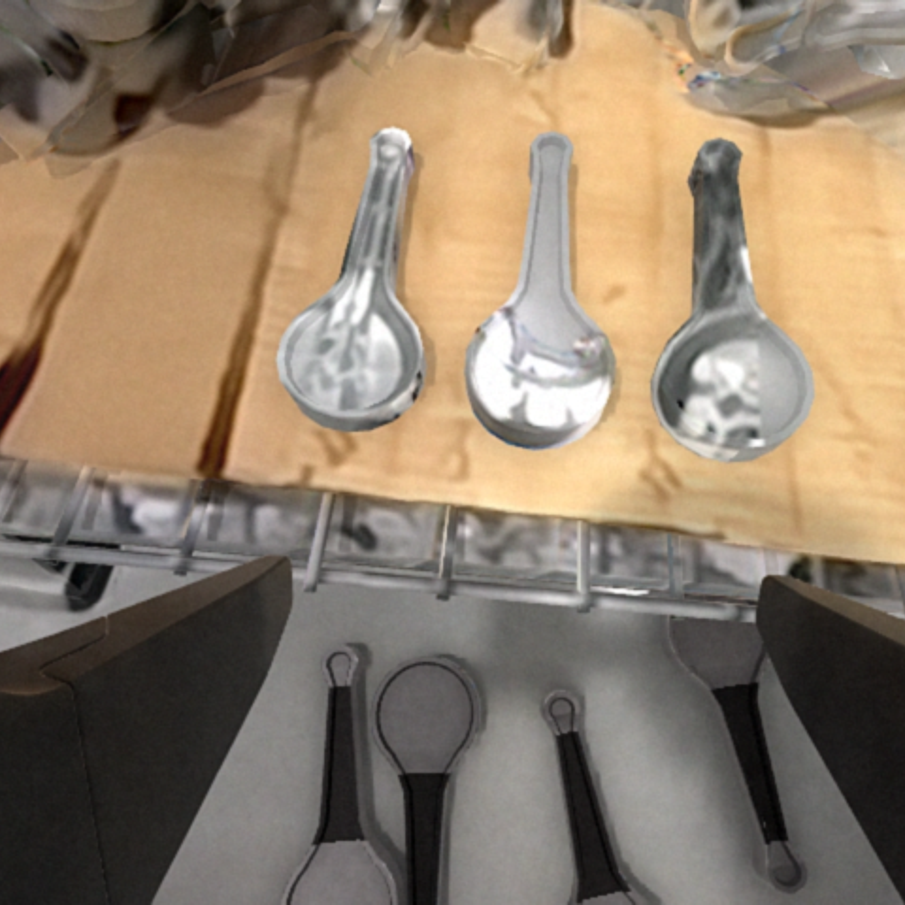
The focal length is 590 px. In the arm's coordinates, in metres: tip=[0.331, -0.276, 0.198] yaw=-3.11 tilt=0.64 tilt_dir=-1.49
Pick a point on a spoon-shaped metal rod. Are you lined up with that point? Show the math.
Spoon-shaped metal rod: pixel (406, 713)
Spot straight below the gripper: (505, 652)
Gap right in the picture ≈ -0.050 m
Gap up in the picture ≈ -0.031 m
Picture right, in the arm's axes = (cos(yaw), sin(yaw)) = (cos(-3.11), sin(-3.11)) = (-1.000, -0.032)
Picture up, in the arm's axes = (-sin(yaw), cos(yaw)) = (0.032, -1.000)
Move = gap right × picture right + gap up × picture up = -0.050 × (-1.000, -0.032) + (-0.031) × (0.032, -1.000) = (0.049, 0.033) m
Goal = tip + move = (0.331, -0.276) + (0.049, 0.033) = (0.380, -0.243) m
Length of the move = √(0.049² + 0.033²) = 0.059 m
Lined up (within 0.02 m)? 0.059 ≥ 0.02, so no
